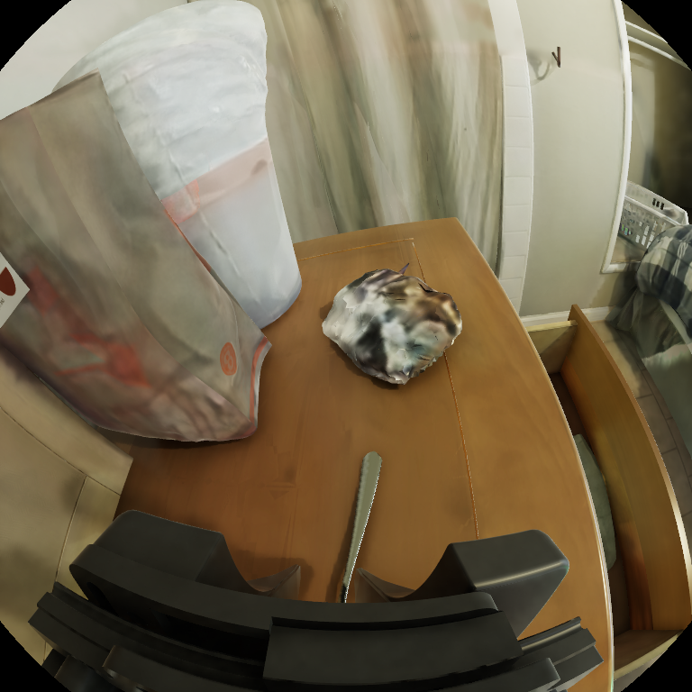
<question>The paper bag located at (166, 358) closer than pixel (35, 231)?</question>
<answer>no</answer>
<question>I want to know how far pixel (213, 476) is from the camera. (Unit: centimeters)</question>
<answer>21.5</answer>
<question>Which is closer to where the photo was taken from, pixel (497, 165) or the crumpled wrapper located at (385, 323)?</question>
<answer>crumpled wrapper located at (385, 323)</answer>
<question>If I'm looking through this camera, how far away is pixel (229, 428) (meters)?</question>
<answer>0.211</answer>
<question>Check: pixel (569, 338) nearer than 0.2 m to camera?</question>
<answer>no</answer>
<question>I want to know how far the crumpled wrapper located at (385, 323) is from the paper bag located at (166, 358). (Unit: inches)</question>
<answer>6.7</answer>
